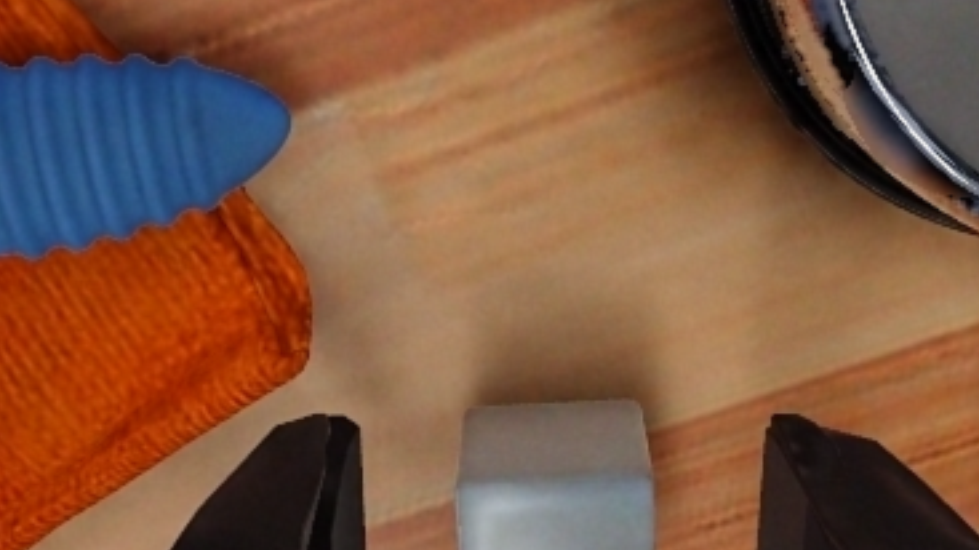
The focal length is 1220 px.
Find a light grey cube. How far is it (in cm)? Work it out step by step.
Location: (550, 548)
Edges: (456, 527), (652, 522)
Size in pixels = sqrt((652 - 456)^2 + (527 - 522)^2) = 196 px
Physical size: about 2.4 cm
Depth = focal length * physical size / size in pixels = 1220 * 2.4 / 196 = 14.9 cm
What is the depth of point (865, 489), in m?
0.132
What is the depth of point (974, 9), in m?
0.125
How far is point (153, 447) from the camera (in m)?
0.163
